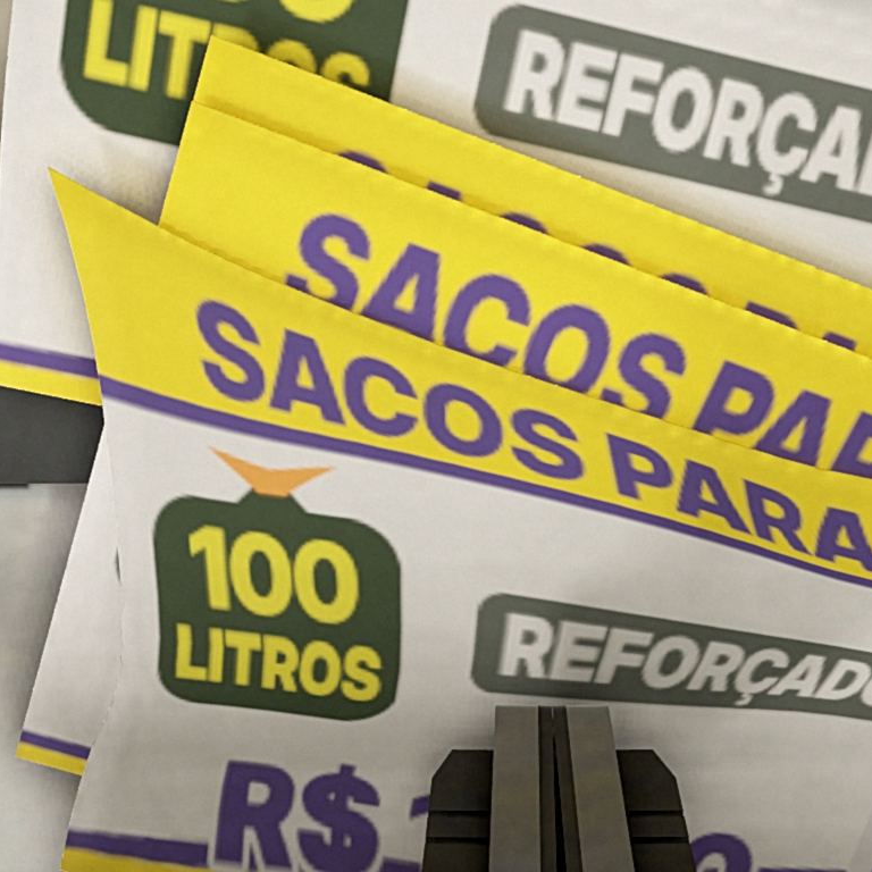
[INFO] end-effector offset to the loose yellow label at column 720, row 350: right: 0.019m, up: 0.050m and forward: 0.018m
[INFO] the point at column 756, row 422 depth (from camera): 0.142m
[INFO] the point at column 327, row 8 fingertip range: 0.093m
[INFO] sideways offset of the point at column 756, row 422 from fingertips: right: 0.024m
[INFO] gripper translation to the point at column 139, row 395: left: 0.048m, up: 0.045m and forward: 0.017m
